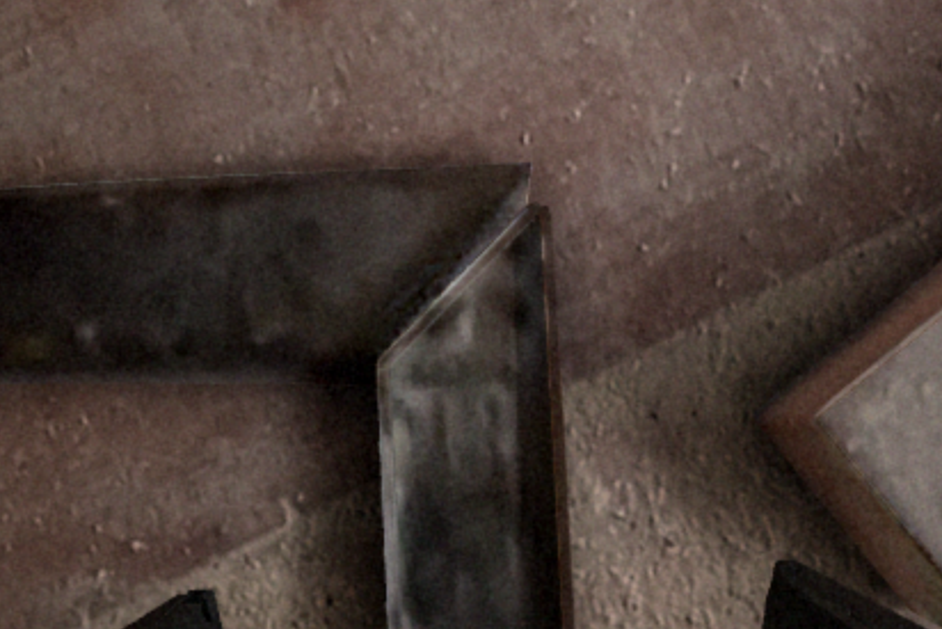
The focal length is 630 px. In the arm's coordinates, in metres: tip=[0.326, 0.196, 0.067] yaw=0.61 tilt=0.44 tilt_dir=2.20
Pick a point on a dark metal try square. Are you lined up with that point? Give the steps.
Dark metal try square: at (225, 255)
Where the gripper would land: (491, 535)
Offset right in the picture: about -0.056 m
Offset up in the picture: about 0.063 m
Picture right, in the arm's axes = (cos(yaw), sin(yaw)) = (cos(0.61), sin(0.61)) = (0.820, 0.573)
Picture up, in the arm's axes = (-sin(yaw), cos(yaw)) = (-0.573, 0.820)
Move = offset right * picture right + offset up * picture up = -0.056 * (0.820, 0.573) + 0.063 * (-0.573, 0.820) = (-0.082, 0.020) m
New position = tip + move = (0.326, 0.196) + (-0.082, 0.020) = (0.244, 0.216) m
Distance to move = sqrt((-0.082)^2 + 0.020^2) = 0.084 m
Lined up (within 0.02 m)? 0.084 >= 0.02, so no
